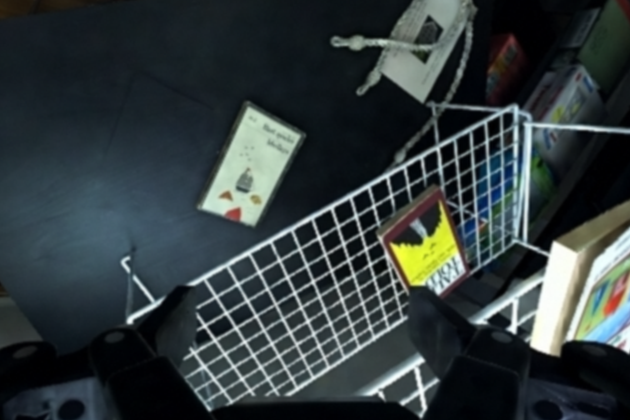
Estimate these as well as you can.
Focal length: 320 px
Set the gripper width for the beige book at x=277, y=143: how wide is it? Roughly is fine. 11 cm
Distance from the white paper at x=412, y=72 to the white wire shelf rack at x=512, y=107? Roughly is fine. roughly 19 cm
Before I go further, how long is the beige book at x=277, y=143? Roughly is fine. It's about 17 cm long.
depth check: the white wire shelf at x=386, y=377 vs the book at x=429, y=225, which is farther The book sits farther back.
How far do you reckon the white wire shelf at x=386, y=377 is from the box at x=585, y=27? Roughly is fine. It's about 118 cm.
